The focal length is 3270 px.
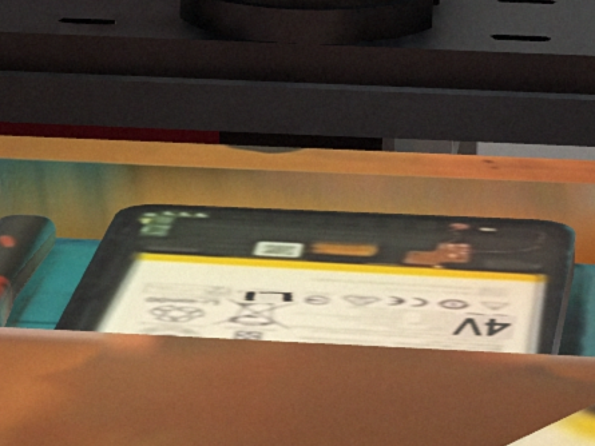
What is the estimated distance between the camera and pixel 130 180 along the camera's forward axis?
0.732 meters

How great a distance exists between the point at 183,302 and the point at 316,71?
16.3cm

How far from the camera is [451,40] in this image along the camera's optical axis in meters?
0.819

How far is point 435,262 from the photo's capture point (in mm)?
692

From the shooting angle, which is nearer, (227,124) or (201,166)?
(201,166)

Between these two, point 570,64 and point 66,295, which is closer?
point 66,295

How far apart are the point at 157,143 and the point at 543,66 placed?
0.371 ft

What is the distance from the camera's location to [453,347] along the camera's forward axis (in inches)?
25.21

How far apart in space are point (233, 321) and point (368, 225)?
0.235 ft

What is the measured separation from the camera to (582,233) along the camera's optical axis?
0.725 meters

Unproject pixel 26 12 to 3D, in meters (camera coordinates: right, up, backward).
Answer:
(-0.070, 0.054, -0.842)

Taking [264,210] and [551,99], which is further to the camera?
[551,99]

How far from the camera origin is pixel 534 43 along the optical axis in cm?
81.8

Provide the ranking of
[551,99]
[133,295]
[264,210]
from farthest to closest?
1. [551,99]
2. [264,210]
3. [133,295]

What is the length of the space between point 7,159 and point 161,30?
103mm

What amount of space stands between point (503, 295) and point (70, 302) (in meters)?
0.089

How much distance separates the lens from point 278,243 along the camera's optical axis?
703 millimetres

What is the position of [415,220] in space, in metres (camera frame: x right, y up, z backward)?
(0.026, 0.000, -0.720)

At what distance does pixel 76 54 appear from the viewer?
822 millimetres

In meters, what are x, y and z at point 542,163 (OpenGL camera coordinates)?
(0.055, 0.013, -0.737)

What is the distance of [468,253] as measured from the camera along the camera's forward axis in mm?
698

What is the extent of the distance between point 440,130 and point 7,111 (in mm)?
109

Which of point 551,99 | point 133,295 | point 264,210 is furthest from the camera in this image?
point 551,99
